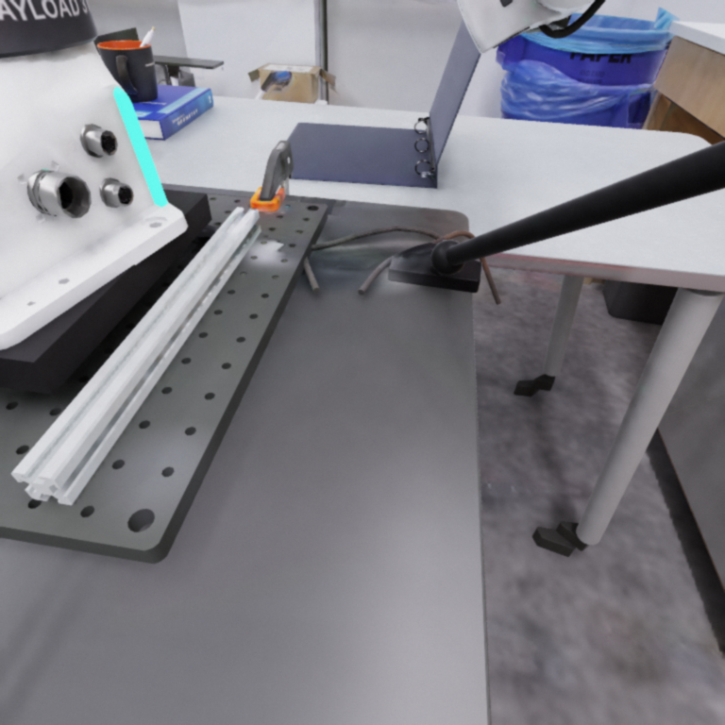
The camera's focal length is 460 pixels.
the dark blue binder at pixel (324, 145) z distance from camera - 32 inches.
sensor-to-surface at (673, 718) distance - 33 inches.
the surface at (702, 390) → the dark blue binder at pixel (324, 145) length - 39 inches.
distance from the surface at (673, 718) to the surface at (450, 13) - 99 inches.
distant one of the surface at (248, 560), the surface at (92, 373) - The surface at (92, 373).
